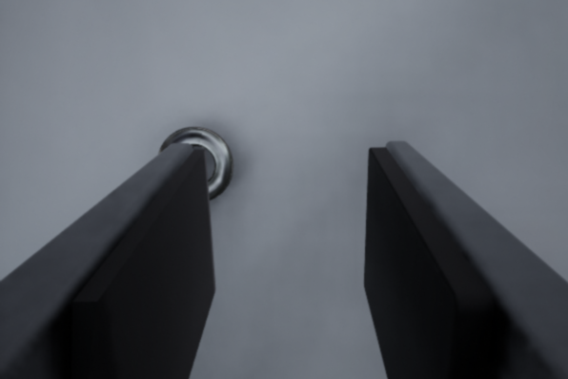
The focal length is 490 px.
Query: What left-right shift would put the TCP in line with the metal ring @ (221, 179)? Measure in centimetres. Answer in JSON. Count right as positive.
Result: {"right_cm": -1.8}
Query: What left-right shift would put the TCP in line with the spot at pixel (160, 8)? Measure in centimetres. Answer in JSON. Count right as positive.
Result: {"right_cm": -3.4}
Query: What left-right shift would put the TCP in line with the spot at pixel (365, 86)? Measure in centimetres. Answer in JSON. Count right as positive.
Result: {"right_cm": 2.0}
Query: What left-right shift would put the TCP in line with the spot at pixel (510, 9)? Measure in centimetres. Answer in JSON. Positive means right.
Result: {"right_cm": 5.7}
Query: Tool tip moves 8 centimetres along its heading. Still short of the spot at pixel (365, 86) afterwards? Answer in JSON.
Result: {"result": false}
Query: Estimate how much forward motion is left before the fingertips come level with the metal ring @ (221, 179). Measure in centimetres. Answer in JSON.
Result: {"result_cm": 3.5}
